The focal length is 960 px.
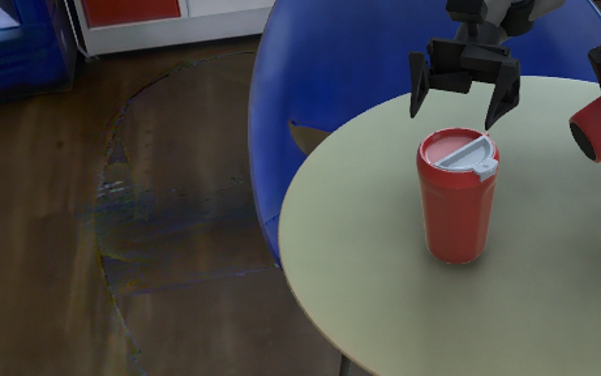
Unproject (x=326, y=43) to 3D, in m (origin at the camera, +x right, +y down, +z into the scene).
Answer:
(0.043, -0.238, 1.586)

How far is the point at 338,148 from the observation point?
4.155 feet

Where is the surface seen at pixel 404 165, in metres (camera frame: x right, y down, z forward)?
(0.133, -0.029, 1.226)

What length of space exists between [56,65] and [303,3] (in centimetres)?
130.6

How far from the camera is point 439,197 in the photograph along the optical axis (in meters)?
1.012

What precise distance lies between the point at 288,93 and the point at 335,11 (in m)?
0.185

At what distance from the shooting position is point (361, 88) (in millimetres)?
1666

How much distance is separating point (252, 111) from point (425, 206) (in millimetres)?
459

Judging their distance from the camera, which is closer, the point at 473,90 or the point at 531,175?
the point at 531,175

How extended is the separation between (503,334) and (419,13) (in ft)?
2.557

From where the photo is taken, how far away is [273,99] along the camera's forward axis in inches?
57.78

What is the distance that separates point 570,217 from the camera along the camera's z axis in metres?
1.124

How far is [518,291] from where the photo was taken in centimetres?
103.9

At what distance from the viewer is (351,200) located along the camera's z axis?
1182 millimetres

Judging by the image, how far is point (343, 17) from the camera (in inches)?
63.02

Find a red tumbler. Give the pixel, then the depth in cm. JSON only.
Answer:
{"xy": [449, 214], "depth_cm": 102.1}

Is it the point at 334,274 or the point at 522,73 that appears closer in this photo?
the point at 334,274
